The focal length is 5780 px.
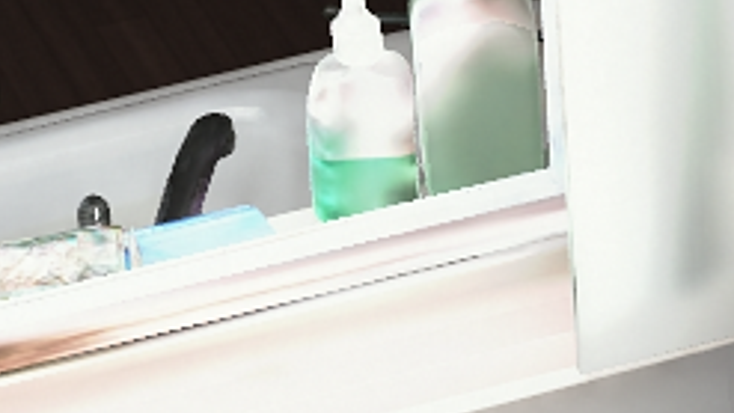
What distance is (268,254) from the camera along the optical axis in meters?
3.31

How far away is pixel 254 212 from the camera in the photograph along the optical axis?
344.7 cm

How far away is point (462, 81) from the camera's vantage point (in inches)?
133.43

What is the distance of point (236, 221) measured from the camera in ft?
11.29

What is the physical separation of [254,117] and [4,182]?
0.18 m

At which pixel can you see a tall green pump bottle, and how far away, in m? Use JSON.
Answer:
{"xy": [459, 135], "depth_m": 3.408}

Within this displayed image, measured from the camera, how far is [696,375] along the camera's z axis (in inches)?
133.16

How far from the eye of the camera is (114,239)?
11.130 feet

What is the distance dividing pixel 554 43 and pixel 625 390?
216mm

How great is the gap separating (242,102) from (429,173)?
63.6 centimetres

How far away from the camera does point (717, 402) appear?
3.40 metres

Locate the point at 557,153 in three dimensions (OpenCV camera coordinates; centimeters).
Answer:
(11.0, -3.1, 333.9)

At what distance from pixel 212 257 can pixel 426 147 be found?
177 mm

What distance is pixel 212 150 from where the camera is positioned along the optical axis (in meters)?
3.72

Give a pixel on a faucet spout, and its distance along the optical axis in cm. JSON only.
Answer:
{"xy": [209, 138], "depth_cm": 373.0}

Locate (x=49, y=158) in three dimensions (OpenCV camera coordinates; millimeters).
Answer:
(-221, -33, 4014)
